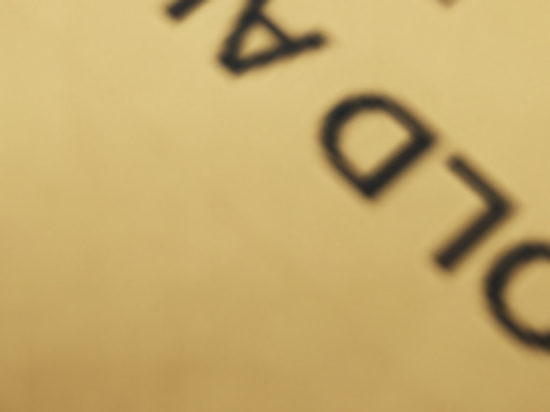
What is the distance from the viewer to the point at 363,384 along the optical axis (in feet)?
0.35

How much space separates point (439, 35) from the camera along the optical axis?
0.388ft

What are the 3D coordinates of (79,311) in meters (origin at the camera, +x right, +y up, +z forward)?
(-0.013, -0.007, 0.107)

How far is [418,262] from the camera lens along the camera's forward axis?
0.362 feet

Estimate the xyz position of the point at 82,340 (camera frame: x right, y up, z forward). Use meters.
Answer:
(-0.013, -0.009, 0.107)

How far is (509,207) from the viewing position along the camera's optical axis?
0.11m

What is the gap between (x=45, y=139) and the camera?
11.3 cm

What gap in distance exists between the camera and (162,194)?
11.1cm

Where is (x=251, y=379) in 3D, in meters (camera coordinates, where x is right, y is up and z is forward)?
(-0.002, -0.012, 0.106)

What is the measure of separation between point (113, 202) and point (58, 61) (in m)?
0.01

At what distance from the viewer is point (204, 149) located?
11.3 centimetres

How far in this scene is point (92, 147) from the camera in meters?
0.11

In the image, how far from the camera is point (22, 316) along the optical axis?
0.11 meters
